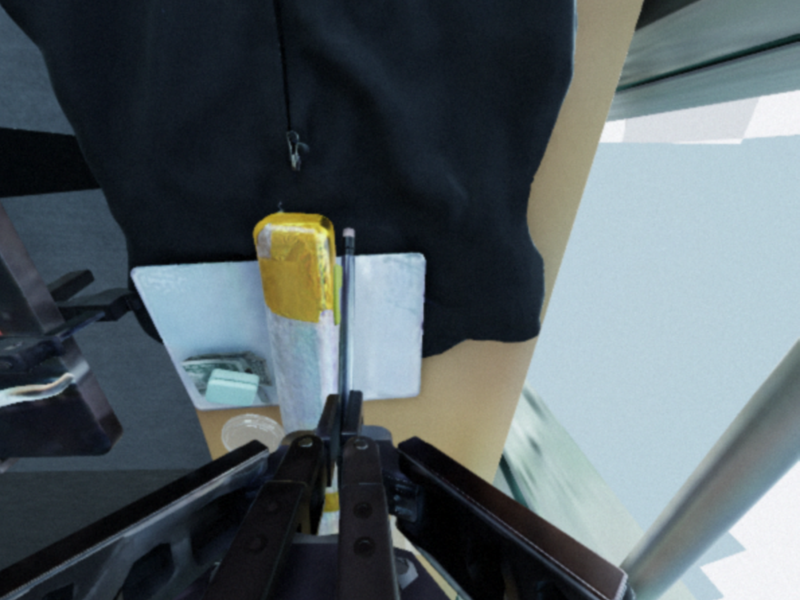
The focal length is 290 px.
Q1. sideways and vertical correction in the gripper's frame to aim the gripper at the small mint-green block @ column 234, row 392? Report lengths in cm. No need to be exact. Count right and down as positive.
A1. -14, 8

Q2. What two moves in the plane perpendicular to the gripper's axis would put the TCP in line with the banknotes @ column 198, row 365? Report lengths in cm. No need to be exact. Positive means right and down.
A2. -18, 5

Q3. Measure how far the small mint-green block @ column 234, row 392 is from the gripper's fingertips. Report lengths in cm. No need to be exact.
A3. 24

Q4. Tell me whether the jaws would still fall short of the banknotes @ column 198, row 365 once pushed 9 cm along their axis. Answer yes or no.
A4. yes

